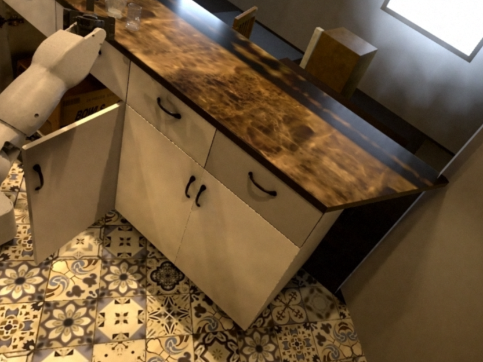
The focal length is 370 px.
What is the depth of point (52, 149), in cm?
126.7
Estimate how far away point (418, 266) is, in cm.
165.6
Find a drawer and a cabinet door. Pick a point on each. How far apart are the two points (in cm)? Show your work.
Drawer: pixel (257, 190), depth: about 128.8 cm
Cabinet door: pixel (252, 267), depth: about 147.8 cm
Offset across the image: about 31.8 cm
Depth offset = 147.8 - 128.8 = 19.0 cm
Total distance = sqrt(offset across the image^2 + depth offset^2) = sqrt(31.8^2 + 19.0^2) = 37.0 cm
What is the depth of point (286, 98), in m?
1.542
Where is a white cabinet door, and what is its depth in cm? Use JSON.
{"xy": [166, 209], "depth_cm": 165.3}
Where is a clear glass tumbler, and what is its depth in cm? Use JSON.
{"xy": [111, 0], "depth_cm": 143.1}
